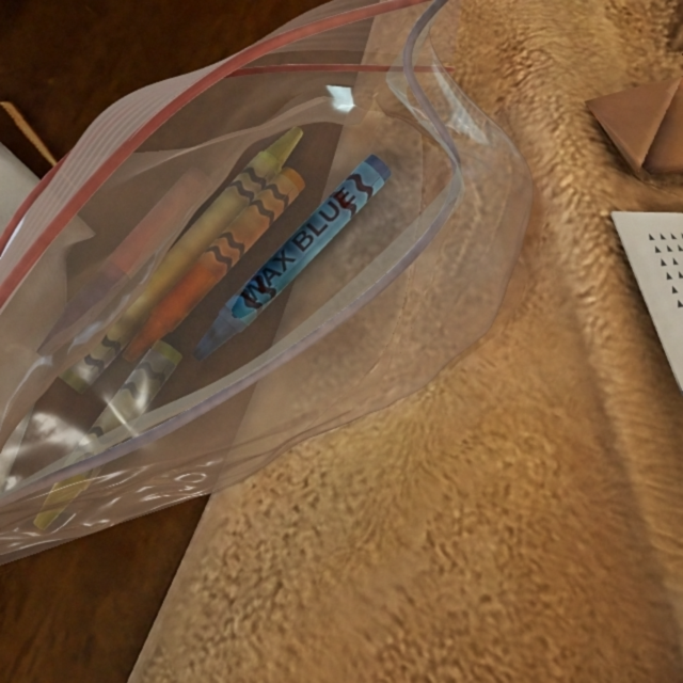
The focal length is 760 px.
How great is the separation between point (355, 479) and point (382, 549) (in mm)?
17

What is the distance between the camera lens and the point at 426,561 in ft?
0.59

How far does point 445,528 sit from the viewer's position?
182 millimetres

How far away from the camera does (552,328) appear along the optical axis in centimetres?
18.9

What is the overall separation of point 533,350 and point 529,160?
0.163ft

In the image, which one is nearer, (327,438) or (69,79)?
(327,438)

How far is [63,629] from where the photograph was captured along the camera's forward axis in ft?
0.59

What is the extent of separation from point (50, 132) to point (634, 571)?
0.19 m

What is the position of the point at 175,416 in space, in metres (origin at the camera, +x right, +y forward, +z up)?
(-0.027, 0.122, -0.012)

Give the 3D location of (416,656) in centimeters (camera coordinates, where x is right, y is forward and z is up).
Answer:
(1.7, 17.5, -7.3)

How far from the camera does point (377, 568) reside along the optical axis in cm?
17.7

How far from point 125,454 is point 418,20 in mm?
98

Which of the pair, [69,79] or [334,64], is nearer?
[334,64]

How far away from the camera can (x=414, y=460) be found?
0.611 feet

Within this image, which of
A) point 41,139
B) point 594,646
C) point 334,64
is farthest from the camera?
point 41,139

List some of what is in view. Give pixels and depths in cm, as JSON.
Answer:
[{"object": "blue crayon", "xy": [261, 289], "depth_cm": 18.9}]

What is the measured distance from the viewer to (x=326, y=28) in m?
0.13

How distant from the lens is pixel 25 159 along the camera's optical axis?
213 millimetres
